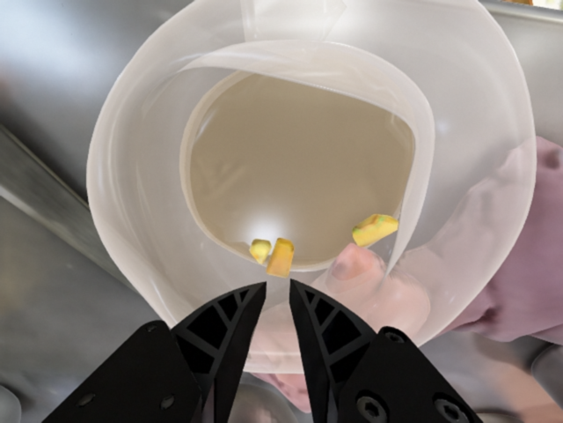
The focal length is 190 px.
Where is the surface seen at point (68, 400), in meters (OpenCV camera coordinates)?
(-0.040, 0.035, 0.036)

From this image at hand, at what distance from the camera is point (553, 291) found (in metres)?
0.090

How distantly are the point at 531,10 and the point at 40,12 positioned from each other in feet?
0.727

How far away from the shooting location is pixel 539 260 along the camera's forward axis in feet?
0.298

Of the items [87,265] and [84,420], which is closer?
[84,420]

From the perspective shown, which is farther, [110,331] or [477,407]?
[477,407]

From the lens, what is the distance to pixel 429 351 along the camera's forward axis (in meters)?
0.194

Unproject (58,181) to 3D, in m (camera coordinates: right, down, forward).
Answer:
(-0.133, -0.018, 0.113)

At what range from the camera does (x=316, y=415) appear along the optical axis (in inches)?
2.28

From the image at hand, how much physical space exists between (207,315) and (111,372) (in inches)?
1.44

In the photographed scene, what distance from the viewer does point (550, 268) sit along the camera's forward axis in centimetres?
8.8

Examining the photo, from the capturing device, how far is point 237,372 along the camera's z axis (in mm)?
70

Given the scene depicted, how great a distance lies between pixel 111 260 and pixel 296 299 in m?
0.139

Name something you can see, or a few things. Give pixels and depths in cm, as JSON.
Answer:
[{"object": "yellow food chunk", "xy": [274, 268], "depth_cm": 13.3}]

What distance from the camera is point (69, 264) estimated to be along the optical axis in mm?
156

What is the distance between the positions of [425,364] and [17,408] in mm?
503

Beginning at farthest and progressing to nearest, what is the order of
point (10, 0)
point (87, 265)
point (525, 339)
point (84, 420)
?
point (525, 339) > point (87, 265) > point (10, 0) > point (84, 420)

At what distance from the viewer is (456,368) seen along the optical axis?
20.6cm
